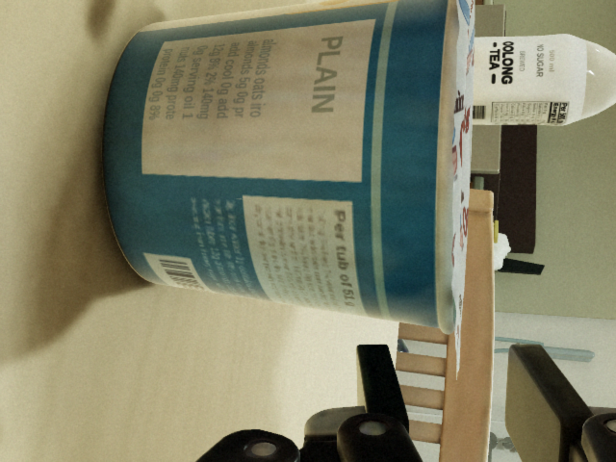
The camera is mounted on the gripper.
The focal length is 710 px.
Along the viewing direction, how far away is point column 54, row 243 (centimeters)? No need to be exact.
15 centimeters.

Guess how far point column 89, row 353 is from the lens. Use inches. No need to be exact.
7 inches.

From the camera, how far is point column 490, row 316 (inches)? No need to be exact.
39 inches.

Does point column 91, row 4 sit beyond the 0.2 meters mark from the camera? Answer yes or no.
No.

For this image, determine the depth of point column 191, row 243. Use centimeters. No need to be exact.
17 centimeters.

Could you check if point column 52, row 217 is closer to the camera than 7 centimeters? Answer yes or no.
No.

